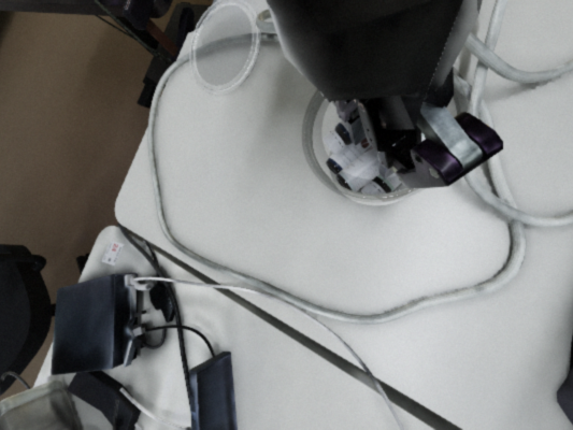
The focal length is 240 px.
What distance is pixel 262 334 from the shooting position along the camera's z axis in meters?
0.27

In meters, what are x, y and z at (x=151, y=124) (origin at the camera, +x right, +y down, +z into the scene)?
(-0.210, -0.141, 0.379)

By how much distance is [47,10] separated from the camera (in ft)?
1.77

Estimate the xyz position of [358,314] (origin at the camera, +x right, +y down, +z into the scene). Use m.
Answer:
(0.072, 0.099, 0.242)

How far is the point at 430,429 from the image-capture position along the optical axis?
207 mm

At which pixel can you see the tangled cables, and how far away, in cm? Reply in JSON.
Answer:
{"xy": [505, 196], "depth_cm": 20.7}

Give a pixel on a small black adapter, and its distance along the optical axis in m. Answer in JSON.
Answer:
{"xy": [208, 382], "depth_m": 0.250}

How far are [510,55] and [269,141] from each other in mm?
258

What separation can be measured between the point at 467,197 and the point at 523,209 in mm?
42

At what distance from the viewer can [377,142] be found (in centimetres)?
13.9

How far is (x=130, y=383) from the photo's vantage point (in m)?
0.33

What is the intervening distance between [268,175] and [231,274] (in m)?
0.13

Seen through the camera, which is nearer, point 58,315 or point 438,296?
point 438,296

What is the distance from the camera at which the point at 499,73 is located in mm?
193

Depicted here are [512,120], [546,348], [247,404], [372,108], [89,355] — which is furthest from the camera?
[89,355]

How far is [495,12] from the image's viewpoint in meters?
0.19

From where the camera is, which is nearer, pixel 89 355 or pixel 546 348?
pixel 546 348

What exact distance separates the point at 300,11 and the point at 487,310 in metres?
0.26

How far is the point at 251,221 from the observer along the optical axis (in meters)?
0.30
